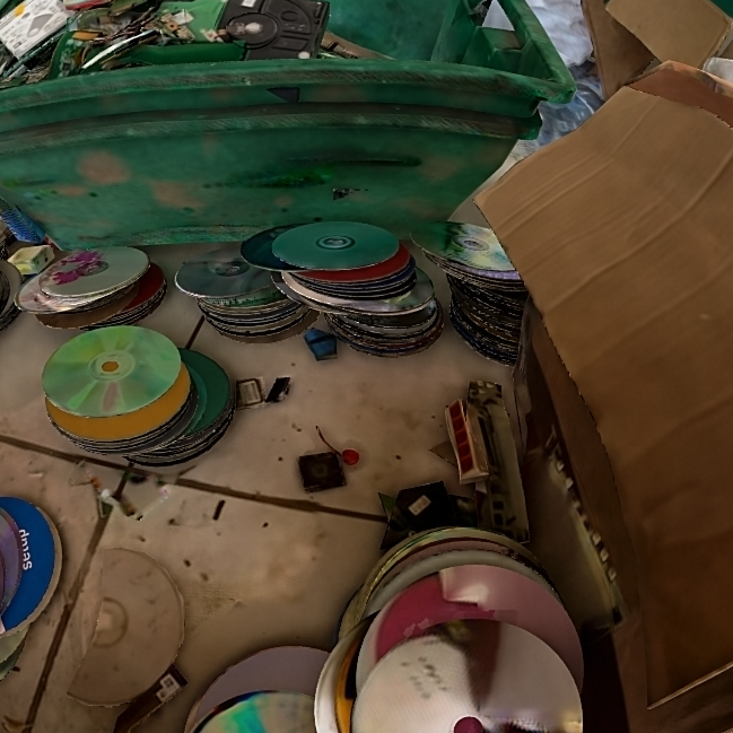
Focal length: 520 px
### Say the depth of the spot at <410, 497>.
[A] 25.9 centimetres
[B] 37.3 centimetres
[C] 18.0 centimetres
[B] 37.3 centimetres

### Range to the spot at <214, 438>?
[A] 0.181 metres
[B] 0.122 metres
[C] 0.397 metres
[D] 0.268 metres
[C] 0.397 metres

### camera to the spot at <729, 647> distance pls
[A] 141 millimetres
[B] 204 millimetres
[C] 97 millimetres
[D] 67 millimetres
[C] 97 millimetres

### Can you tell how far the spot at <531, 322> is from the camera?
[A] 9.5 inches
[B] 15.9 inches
[B] 15.9 inches

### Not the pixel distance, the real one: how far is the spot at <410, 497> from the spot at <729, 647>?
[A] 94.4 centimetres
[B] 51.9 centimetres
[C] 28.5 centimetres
[C] 28.5 centimetres

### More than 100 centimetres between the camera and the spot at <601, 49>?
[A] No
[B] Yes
[A] No

